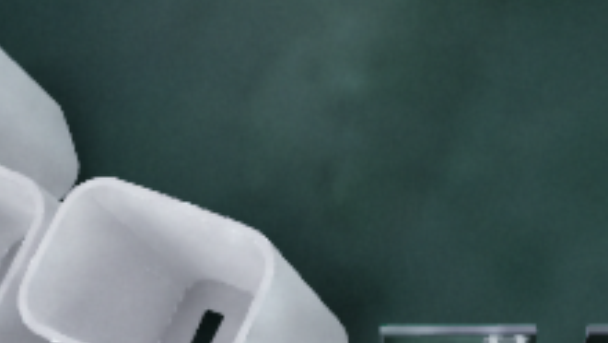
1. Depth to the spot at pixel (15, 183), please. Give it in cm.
Approx. 22.1 cm
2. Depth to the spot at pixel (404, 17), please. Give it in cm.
Approx. 27.3 cm
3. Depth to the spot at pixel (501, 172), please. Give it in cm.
Approx. 25.3 cm
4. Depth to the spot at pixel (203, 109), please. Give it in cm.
Approx. 27.9 cm
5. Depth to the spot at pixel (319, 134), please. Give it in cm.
Approx. 26.8 cm
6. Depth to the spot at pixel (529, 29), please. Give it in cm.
Approx. 26.4 cm
